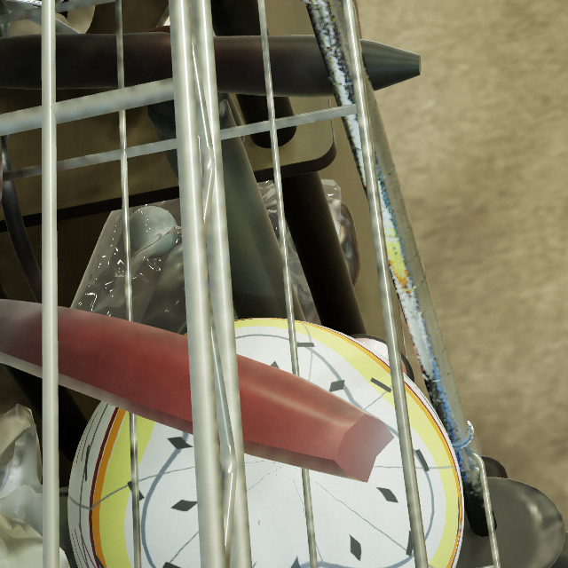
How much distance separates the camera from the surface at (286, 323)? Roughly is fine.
Roughly 0.98 m from the viewpoint.

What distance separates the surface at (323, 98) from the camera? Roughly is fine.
1.07 m.

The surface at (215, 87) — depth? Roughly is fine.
The depth is 0.33 m.

